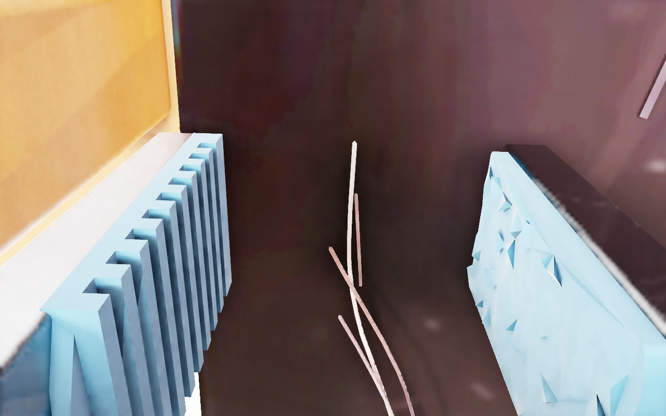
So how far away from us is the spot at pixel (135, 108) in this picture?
46.4 centimetres.
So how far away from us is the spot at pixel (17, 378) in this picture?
3.2 centimetres.
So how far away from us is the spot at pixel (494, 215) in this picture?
6.8 centimetres.
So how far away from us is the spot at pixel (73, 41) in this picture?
35.3 centimetres.
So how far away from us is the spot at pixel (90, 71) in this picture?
37.8 centimetres.
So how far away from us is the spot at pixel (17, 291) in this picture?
3.8 centimetres.
